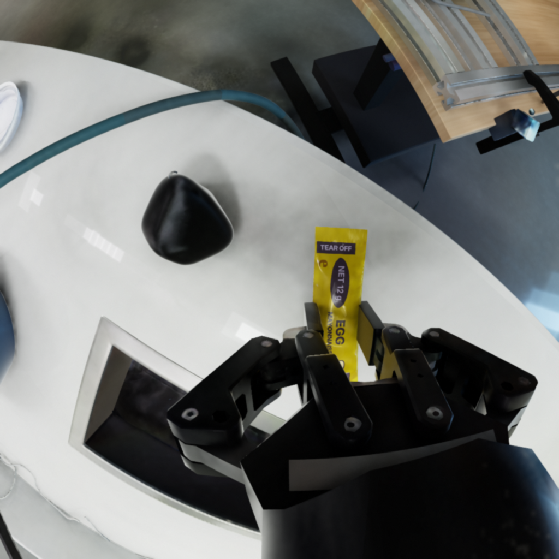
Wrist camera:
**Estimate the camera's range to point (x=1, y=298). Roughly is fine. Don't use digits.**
Twenty centimetres.

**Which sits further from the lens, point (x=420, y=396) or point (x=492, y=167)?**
Point (x=492, y=167).

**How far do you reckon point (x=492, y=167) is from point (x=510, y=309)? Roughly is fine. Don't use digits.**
One hundred twenty-seven centimetres.

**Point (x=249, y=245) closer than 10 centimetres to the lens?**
No.

